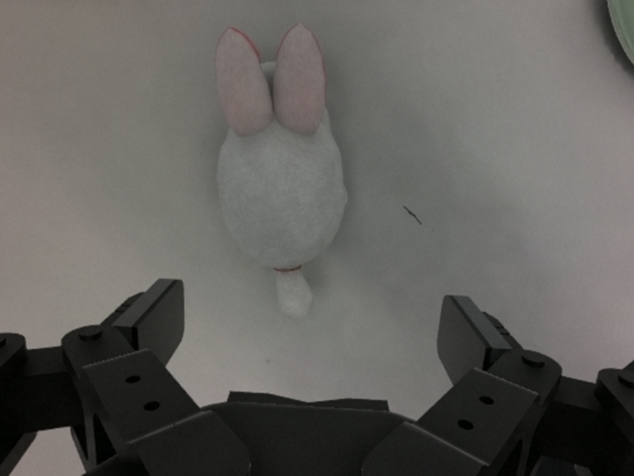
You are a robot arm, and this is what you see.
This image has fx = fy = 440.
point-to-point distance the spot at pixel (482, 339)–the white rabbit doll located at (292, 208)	148 millimetres
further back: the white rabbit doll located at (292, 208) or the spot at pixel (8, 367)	the white rabbit doll located at (292, 208)
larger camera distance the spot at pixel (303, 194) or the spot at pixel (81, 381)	the spot at pixel (303, 194)
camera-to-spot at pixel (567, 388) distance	100 millimetres
